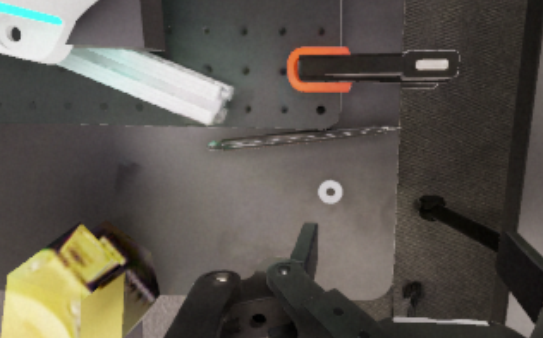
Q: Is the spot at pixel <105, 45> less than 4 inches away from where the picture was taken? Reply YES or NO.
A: NO
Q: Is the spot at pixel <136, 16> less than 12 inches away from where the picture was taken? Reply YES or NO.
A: YES
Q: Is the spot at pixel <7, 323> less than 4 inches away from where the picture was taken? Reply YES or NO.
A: NO
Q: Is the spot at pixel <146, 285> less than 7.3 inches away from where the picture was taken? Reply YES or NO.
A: NO
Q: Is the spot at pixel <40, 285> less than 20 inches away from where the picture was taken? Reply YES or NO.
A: YES
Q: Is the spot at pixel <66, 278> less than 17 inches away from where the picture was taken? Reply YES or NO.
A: YES
